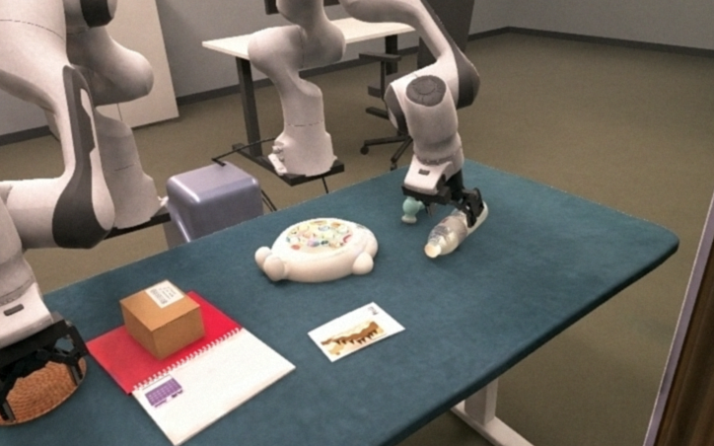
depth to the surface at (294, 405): 81.3 cm
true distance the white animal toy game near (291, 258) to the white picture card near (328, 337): 21.6 cm
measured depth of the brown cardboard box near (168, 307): 92.1 cm
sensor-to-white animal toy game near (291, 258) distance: 109.1 cm
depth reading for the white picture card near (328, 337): 93.6 cm
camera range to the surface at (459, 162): 102.3 cm
